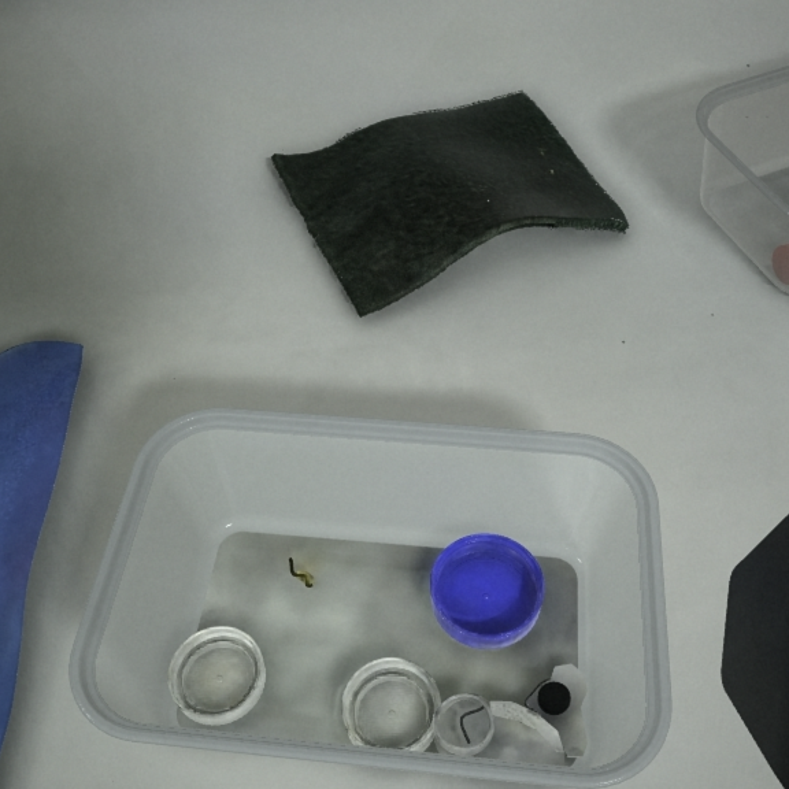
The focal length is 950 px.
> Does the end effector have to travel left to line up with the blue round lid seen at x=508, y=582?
nope
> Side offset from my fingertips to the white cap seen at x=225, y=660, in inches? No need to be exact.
About 2in to the left.
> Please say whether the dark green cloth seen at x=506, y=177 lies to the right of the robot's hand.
yep
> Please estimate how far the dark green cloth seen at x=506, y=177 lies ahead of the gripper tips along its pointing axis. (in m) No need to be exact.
0.40m more.
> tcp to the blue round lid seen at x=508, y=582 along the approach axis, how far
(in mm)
Approximately 236mm.
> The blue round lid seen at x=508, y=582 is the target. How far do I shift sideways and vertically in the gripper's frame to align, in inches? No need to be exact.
You'd move 2in to the right and 4in down.
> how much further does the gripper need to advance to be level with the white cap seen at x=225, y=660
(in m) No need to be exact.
I'd say 0.22m.
